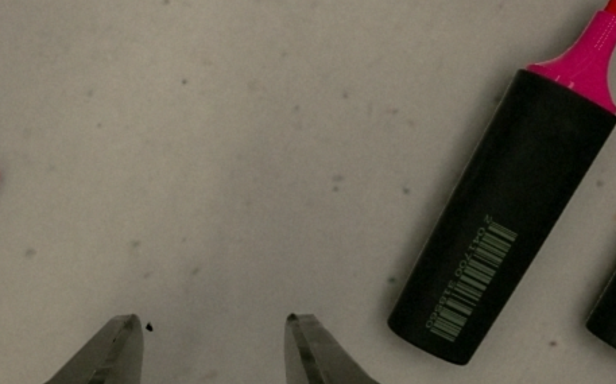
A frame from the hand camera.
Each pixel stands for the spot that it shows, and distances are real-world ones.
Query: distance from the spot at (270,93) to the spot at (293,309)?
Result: They're about 5.8 centimeters apart.
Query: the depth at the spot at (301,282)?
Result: Maybe 20.9 centimeters.
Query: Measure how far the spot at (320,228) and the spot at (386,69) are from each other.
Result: ~4.5 centimeters
